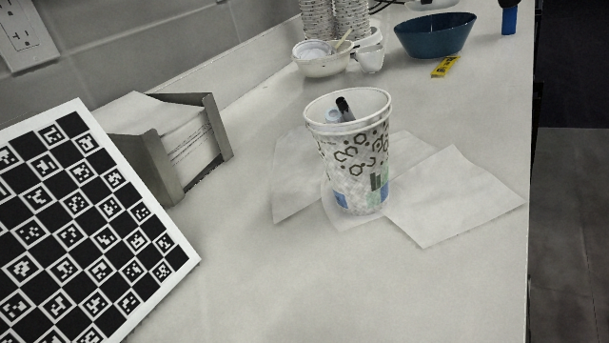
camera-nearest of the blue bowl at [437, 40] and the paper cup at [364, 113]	the paper cup
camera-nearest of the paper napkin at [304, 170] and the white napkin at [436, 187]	the white napkin
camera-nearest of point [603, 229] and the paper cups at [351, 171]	the paper cups at [351, 171]
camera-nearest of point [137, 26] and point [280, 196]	point [280, 196]
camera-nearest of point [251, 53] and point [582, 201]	point [251, 53]
